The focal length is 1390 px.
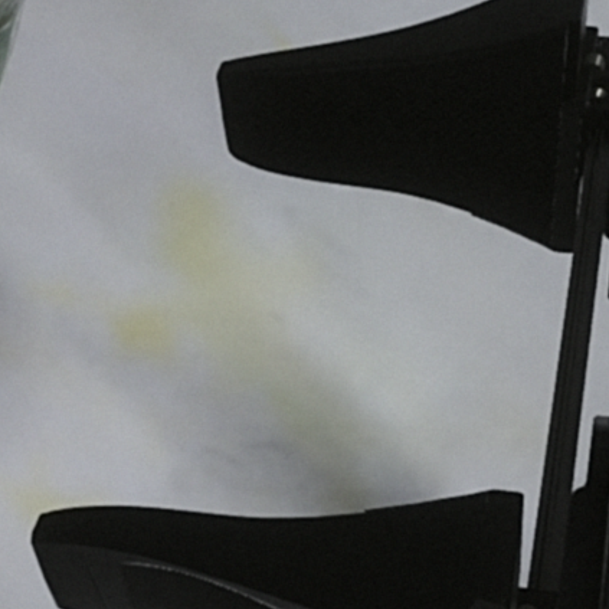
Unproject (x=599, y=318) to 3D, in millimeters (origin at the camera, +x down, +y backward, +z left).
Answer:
(5, -521, -111)

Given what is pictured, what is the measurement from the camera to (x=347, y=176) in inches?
11.23

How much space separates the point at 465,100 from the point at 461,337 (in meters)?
0.226

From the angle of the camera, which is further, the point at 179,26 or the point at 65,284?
the point at 179,26

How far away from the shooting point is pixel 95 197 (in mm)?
448

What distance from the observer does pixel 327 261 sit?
18.76 inches

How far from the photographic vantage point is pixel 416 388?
461 mm

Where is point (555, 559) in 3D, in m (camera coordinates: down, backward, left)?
(0.037, -0.201, -0.037)

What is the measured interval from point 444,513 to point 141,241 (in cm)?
27.7

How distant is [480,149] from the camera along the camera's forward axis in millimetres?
273

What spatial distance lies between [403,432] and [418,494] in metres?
0.022

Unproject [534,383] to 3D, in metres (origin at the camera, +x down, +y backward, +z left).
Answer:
(0.028, -0.486, -0.081)

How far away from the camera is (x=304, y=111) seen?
274 millimetres

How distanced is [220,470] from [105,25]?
17.5 cm

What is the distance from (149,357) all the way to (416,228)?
12.9cm

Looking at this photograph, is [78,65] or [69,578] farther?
[78,65]

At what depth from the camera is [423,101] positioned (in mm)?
267

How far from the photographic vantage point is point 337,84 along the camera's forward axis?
0.879 feet

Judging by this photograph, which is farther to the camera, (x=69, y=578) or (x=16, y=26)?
(x=16, y=26)

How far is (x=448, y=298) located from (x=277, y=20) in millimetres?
130

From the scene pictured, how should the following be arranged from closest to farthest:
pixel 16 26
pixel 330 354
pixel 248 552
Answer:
pixel 248 552 < pixel 16 26 < pixel 330 354

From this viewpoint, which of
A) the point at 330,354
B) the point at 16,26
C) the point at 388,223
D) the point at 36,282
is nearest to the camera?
the point at 16,26

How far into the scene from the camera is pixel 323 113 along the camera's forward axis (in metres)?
0.274
